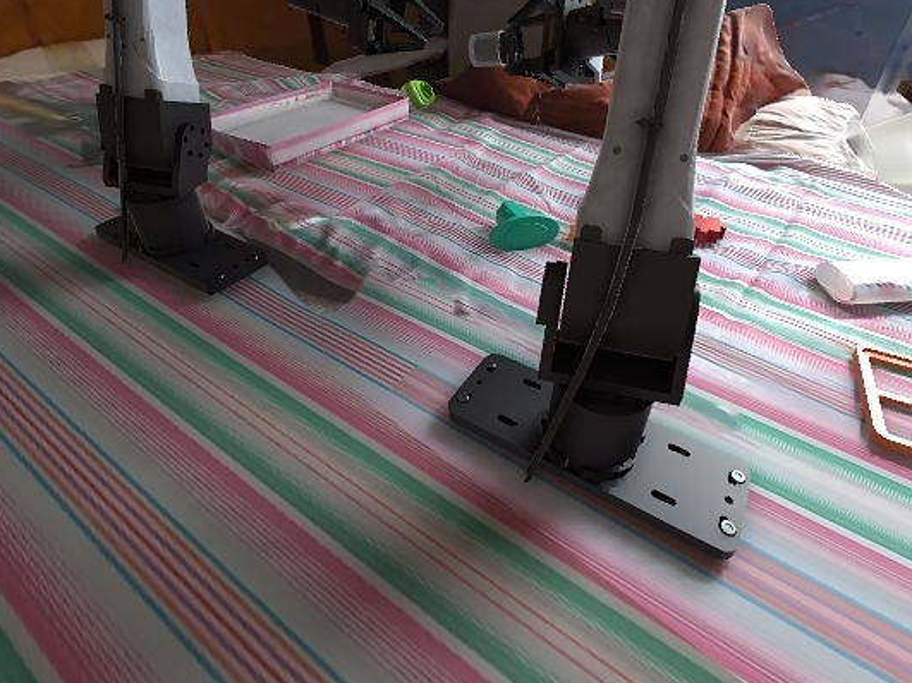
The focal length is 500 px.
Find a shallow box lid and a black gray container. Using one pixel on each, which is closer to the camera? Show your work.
Shallow box lid: at (303, 120), depth ≈ 86.0 cm
Black gray container: at (480, 52), depth ≈ 67.1 cm
Depths: 67.1 < 86.0
Closer to the camera: black gray container
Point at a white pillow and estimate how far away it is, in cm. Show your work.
Position in the image: (809, 119)
Opposite edges: (752, 118), (870, 143)
Size in the image = √((870 - 752)² + (143 - 118)²) = 121 px
Actual size ≈ 21.6 cm
Distance = focal length · actual size / size in the image = 500 · 21.6 / 121 = 89.3 cm
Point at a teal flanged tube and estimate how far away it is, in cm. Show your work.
Position in the image: (509, 235)
Opposite edges: (496, 221), (548, 243)
Size in the image = √((548 - 496)² + (243 - 221)²) = 56 px
Actual size ≈ 6.5 cm
Distance = focal length · actual size / size in the image = 500 · 6.5 / 56 = 58.0 cm
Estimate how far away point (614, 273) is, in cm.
26.8
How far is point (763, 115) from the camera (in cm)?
88.6
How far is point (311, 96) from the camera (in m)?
0.94
